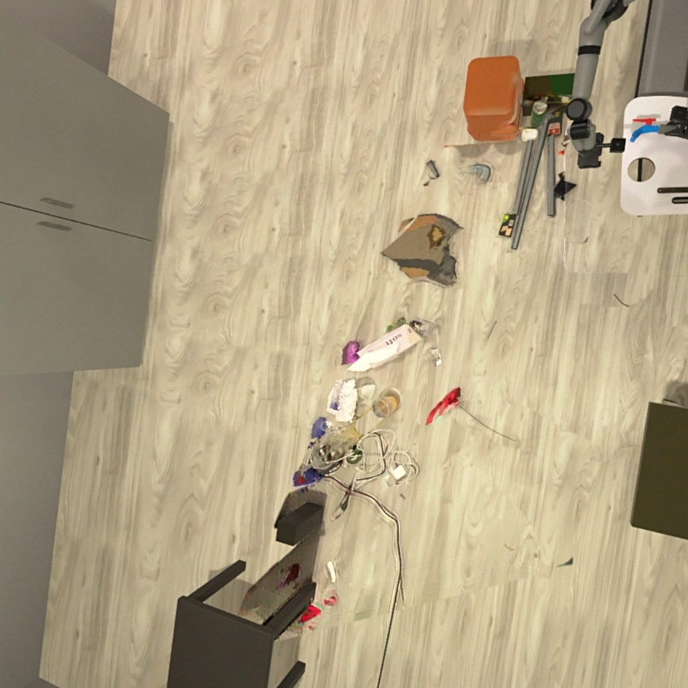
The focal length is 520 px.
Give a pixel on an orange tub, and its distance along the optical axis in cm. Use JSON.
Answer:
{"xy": [493, 102], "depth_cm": 194.9}

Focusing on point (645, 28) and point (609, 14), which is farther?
point (645, 28)

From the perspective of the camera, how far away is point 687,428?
5.659ft

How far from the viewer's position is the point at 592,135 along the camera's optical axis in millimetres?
1577

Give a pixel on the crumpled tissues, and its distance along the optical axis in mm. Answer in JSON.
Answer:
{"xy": [342, 409], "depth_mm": 2466}

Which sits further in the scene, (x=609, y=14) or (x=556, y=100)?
(x=556, y=100)

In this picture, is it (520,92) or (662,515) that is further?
(520,92)

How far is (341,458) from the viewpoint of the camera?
249.5cm

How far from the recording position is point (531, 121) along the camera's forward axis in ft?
7.00

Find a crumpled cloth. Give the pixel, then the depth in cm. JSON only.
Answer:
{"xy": [426, 250], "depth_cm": 228.5}

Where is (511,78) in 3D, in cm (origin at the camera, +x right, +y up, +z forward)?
(63.6, 100.2, 192.4)

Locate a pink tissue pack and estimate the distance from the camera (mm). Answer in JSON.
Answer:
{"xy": [382, 351], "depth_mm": 2349}

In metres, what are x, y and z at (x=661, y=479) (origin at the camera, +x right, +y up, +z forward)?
(1.095, -0.463, 1.754)

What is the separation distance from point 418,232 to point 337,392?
2.742 feet

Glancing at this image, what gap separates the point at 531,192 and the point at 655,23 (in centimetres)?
70.5

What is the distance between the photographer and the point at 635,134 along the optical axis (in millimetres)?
1745

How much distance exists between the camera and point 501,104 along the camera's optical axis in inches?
76.30

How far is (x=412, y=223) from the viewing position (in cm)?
234.2

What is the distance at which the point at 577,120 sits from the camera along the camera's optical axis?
154.7 centimetres

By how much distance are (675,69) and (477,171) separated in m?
0.77

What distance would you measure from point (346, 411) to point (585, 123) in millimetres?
1529
